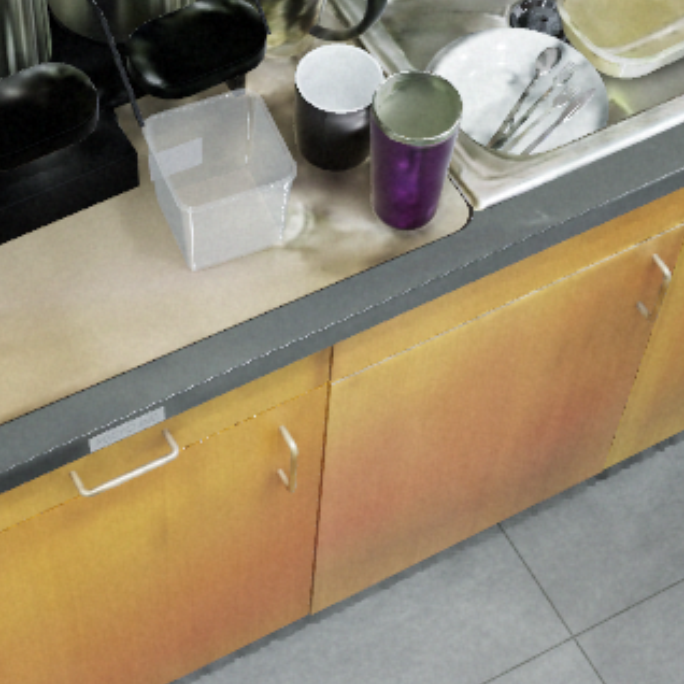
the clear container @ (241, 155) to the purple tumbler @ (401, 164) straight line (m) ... 0.20
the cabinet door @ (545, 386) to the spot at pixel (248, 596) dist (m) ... 0.44
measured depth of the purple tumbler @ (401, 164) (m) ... 1.74
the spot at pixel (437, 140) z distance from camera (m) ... 1.71
